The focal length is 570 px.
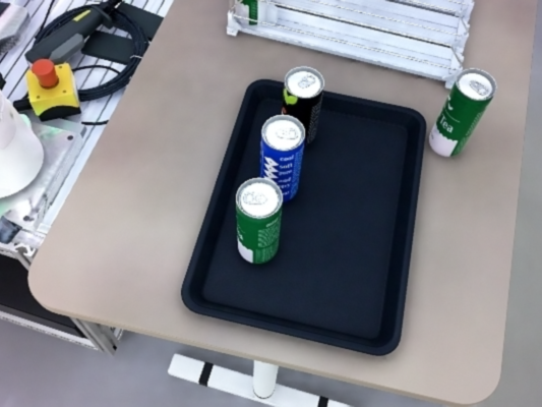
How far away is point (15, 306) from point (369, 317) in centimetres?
101.8

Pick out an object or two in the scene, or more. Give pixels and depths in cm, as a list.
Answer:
- green soda can [473, 97]: 73.4 cm
- tied cable coil [124, 75]: 107.4 cm
- emergency stop box [49, 80]: 97.5 cm
- enabling switch [54, 51]: 106.2 cm

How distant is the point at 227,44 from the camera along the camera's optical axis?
0.939m

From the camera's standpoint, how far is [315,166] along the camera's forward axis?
82.7 centimetres

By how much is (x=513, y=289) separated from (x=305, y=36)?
3.761 feet

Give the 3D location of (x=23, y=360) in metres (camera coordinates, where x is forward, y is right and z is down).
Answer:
(1.563, -0.671, 0.426)

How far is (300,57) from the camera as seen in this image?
0.931 meters

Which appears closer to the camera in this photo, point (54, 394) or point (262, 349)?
point (262, 349)

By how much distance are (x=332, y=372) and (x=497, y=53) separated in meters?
0.602

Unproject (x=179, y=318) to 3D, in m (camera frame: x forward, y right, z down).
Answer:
(0.715, -0.114, 0.143)

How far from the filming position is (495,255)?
30.36 inches

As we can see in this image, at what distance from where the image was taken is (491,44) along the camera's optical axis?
3.147 feet

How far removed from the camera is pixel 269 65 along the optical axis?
920 millimetres

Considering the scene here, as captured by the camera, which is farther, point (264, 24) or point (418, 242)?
point (264, 24)

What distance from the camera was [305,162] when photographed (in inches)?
32.66

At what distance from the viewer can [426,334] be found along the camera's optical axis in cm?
71.6

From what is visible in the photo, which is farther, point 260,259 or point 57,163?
point 57,163

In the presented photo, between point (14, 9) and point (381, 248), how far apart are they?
86.9cm
